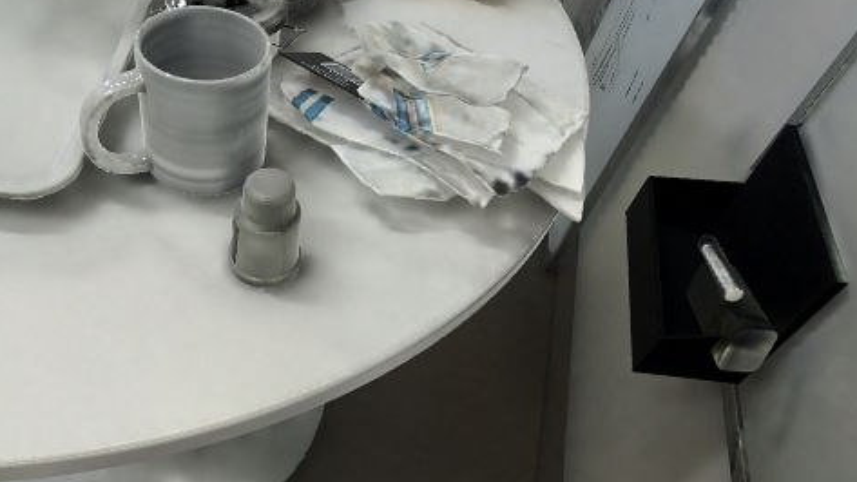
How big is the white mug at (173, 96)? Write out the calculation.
Real size ≈ 11.6 cm
Opposite edges: (168, 186), (180, 7)
Size in the image = sqrt((180 - 168)^2 + (186 - 7)^2) = 179 px
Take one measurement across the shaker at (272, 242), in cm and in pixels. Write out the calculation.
Real size ≈ 4.0 cm
Opposite edges: (232, 240), (300, 245)
Size in the image = sqrt((300 - 232)^2 + (245 - 240)^2) = 68 px
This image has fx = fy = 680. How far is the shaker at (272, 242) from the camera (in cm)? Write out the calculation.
Depth = focal length * real size / size in the image = 680 * 4.0 / 68 = 40.0 cm
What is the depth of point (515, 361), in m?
1.27
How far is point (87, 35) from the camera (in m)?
0.55
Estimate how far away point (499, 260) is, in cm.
45.7
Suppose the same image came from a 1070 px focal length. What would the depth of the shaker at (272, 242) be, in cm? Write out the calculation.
Depth = focal length * real size / size in the image = 1070 * 4.0 / 68 = 62.9 cm
